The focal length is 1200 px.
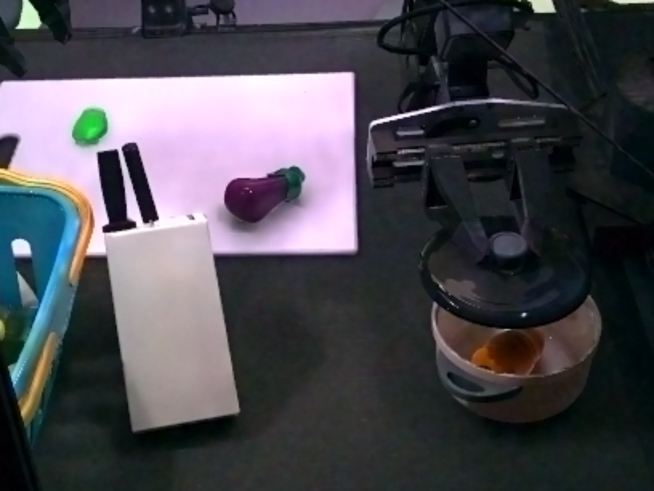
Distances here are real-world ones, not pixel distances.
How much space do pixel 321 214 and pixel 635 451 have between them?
13.39 inches

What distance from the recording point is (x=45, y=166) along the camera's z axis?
3.602ft

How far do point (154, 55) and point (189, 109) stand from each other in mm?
127

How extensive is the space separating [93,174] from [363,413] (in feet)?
1.230

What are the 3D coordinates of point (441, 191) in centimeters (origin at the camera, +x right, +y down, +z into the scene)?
(7.8, -3.6, 81.6)

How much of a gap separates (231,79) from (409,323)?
38.7cm

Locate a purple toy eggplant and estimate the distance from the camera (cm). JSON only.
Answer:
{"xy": [250, 206], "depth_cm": 100.5}

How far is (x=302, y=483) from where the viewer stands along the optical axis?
2.670 feet

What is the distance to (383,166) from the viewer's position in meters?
0.860

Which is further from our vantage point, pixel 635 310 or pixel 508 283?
pixel 635 310

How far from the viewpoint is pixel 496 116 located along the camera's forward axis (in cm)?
85.9

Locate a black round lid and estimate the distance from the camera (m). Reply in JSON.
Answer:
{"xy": [497, 292], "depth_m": 0.790}

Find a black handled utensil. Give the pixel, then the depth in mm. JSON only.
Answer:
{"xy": [109, 183], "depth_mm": 813}

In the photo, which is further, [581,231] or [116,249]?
[581,231]

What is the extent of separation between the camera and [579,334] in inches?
34.74

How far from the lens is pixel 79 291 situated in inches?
38.24

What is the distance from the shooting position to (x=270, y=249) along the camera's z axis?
996 millimetres

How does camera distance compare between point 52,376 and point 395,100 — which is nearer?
point 52,376

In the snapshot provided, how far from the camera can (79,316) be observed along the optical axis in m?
0.948

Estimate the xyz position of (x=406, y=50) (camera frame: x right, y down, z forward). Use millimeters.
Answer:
(54, -132, 817)
